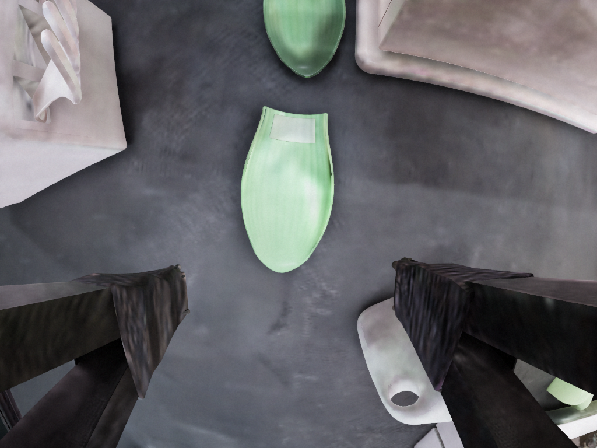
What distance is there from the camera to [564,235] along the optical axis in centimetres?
12.3

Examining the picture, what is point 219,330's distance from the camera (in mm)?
137

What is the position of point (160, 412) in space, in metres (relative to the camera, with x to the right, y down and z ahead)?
(-0.085, 0.116, 0.150)

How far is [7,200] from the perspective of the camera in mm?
105

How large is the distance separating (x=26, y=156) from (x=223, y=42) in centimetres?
9.1

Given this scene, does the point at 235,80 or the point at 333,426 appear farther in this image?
the point at 333,426

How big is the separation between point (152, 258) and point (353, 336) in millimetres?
102

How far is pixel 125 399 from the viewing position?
4.3cm

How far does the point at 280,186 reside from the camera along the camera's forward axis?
0.399 feet

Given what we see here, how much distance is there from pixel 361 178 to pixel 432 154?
0.034 metres

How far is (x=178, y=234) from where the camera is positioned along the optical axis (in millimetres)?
129

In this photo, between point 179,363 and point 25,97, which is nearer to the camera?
point 25,97

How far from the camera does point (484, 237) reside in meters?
0.125

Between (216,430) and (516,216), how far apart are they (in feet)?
0.670

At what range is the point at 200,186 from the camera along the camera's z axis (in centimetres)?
12.5

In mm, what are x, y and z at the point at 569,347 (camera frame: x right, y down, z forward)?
(29, 13, 21)
